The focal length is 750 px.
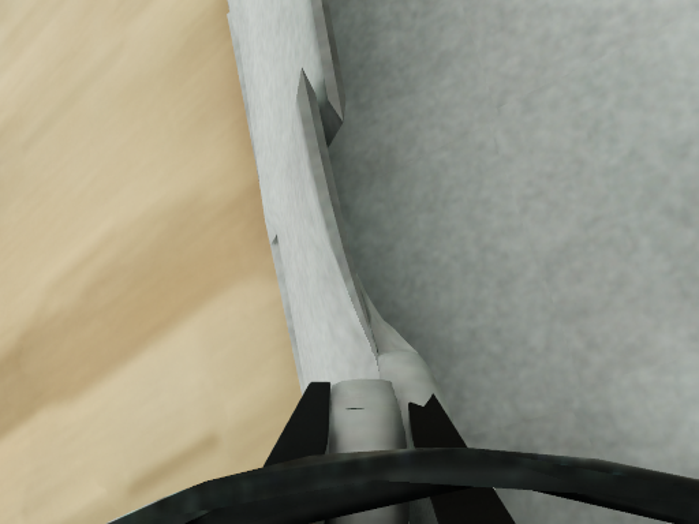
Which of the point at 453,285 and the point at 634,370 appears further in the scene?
the point at 453,285

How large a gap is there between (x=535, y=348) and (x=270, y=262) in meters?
0.091

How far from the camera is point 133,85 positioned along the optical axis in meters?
0.281

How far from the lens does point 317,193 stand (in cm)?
15.2

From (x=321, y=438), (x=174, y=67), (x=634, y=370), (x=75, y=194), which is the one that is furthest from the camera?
(x=75, y=194)

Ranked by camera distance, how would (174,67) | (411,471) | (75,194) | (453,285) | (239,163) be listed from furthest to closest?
(75,194) > (174,67) > (239,163) > (453,285) > (411,471)

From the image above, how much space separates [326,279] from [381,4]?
0.090 metres

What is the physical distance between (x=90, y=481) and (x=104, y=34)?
16.9 cm

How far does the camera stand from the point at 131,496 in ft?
0.847

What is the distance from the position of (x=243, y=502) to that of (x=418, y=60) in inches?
6.27

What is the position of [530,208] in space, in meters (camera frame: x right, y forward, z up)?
(0.043, 0.179, 0.013)

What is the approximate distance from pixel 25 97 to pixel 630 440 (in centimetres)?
27.9

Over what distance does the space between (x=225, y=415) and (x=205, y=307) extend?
0.117 ft

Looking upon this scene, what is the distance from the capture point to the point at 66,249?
0.295 metres

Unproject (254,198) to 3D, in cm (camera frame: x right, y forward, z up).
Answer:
(-3.0, 23.9, 2.0)

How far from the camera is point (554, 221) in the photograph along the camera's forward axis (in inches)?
6.91

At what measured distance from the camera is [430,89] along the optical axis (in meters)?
0.199

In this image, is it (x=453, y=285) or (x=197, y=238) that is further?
(x=197, y=238)

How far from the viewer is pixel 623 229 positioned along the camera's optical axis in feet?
0.546

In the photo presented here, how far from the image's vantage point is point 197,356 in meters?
0.247

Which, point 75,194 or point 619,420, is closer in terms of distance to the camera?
point 619,420

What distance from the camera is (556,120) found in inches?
7.01

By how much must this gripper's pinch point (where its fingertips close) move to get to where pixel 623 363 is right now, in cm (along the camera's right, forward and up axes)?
(5.6, 3.3, 0.2)

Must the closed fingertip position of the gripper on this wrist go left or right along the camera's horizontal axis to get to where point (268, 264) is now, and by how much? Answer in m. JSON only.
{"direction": "left", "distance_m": 0.028}

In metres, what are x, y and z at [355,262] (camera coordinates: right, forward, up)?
(0.002, 0.208, 0.000)

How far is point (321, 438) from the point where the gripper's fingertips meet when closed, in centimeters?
2.0

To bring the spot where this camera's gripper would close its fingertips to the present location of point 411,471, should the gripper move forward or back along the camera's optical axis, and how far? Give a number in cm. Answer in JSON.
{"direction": "back", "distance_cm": 6.5}
